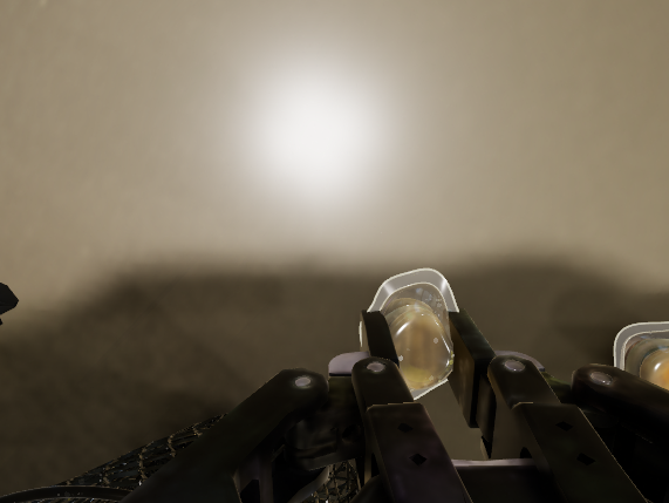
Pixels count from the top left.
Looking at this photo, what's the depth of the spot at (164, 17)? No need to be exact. about 22 cm
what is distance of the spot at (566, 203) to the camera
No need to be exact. about 21 cm
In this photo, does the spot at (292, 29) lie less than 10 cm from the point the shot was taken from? no
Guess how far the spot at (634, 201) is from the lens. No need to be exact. about 21 cm
